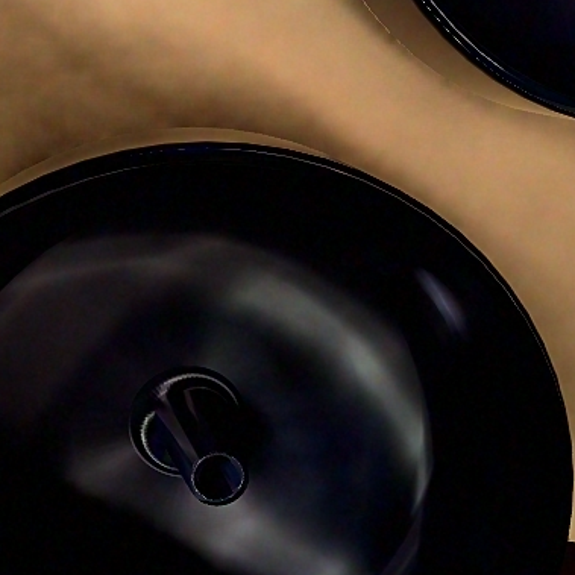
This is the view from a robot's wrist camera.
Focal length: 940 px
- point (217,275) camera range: 0.114m
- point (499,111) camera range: 0.135m
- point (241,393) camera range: 0.120m
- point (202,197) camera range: 0.107m
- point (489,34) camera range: 0.119m
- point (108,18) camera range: 0.122m
